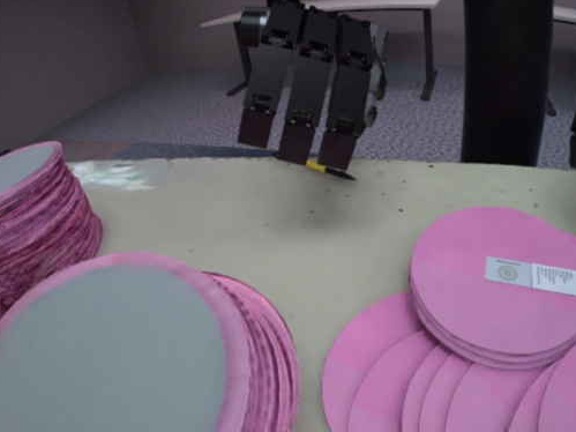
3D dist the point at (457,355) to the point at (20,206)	15.6 inches
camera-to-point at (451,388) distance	8.1 inches
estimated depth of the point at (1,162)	14.2 inches
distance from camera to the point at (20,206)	11.5 inches
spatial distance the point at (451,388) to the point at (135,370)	7.4 inches
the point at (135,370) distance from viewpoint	5.7 inches
